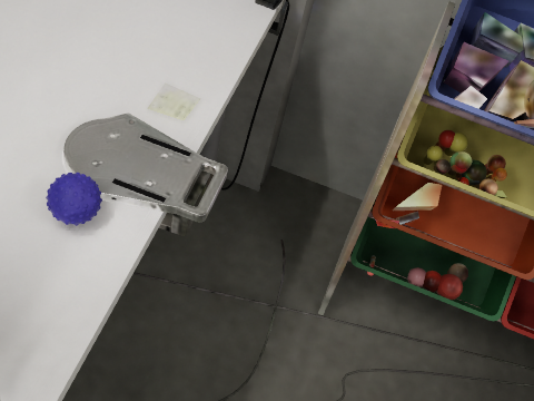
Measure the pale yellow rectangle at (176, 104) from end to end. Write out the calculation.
Physical size ≈ 7.3 cm
Endpoints: (156, 95), (191, 111)
Apparent size = √((191 − 156)² + (111 − 95)²) = 38 px
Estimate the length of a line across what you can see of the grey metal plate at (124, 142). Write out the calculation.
Physical size ≈ 28.5 cm
Endpoints: (71, 132), (211, 208)
Apparent size = √((211 − 71)² + (208 − 132)²) = 159 px
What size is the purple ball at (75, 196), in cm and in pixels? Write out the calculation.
Physical size ≈ 8.3 cm
Endpoints: (55, 217), (93, 180)
Apparent size = √((93 − 55)² + (217 − 180)²) = 53 px
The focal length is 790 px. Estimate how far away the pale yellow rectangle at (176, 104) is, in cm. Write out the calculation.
Depth = focal length × physical size ÷ apparent size = 790 × 7.3 ÷ 38 = 151.8 cm
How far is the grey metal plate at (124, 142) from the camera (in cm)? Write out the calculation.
Depth = focal length × physical size ÷ apparent size = 790 × 28.5 ÷ 159 = 141.6 cm
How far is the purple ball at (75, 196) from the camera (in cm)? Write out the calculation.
Depth = focal length × physical size ÷ apparent size = 790 × 8.3 ÷ 53 = 123.7 cm
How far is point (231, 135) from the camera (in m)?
2.211
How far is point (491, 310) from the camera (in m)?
2.018
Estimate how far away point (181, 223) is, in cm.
138.0
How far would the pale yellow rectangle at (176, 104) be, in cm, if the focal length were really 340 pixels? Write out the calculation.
Depth = focal length × physical size ÷ apparent size = 340 × 7.3 ÷ 38 = 65.3 cm
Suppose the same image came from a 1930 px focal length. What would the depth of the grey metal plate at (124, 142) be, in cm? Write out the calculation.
Depth = focal length × physical size ÷ apparent size = 1930 × 28.5 ÷ 159 = 345.9 cm
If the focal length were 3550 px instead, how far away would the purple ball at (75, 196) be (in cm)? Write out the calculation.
Depth = focal length × physical size ÷ apparent size = 3550 × 8.3 ÷ 53 = 555.9 cm
